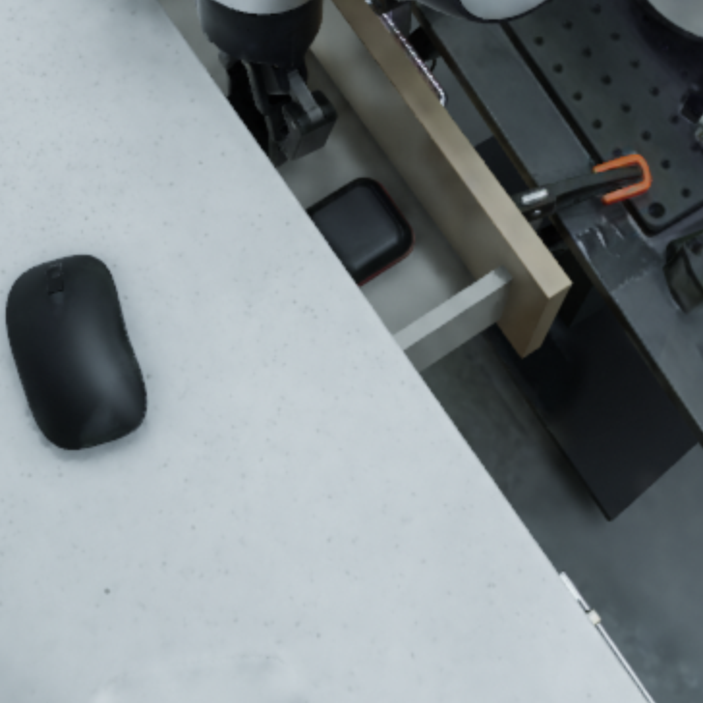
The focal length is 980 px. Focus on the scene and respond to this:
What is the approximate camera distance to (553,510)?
4.574ft

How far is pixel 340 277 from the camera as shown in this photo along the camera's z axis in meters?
0.58

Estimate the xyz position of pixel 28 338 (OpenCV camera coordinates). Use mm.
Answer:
(-171, -5, 554)

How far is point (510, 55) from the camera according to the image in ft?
2.39

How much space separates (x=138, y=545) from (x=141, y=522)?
0.042 feet

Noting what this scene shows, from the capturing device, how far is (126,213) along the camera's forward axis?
1.966 feet

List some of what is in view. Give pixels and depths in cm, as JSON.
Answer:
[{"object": "black computer mouse", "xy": [95, 364], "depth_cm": 54.5}]

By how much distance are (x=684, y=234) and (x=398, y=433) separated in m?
0.28

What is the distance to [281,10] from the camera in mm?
565

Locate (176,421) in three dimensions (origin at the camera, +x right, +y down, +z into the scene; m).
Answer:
(-0.096, 0.041, 0.566)

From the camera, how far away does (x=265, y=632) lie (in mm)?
533

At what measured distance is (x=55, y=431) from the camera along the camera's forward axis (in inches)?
21.52

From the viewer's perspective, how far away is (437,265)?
749 millimetres
